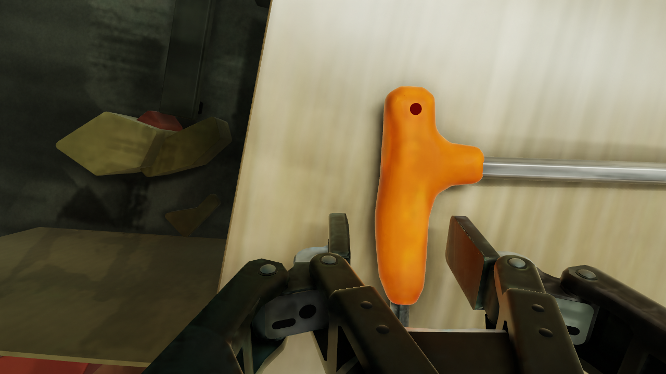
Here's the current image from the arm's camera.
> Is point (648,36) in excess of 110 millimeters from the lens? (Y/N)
Y
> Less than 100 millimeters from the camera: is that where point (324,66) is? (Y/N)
N
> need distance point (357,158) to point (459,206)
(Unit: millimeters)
54
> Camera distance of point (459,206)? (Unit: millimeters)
190
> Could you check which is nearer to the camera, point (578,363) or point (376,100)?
point (578,363)
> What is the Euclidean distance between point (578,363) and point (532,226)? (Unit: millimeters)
123
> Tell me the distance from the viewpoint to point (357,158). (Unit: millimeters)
188
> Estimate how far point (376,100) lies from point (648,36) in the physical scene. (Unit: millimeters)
129
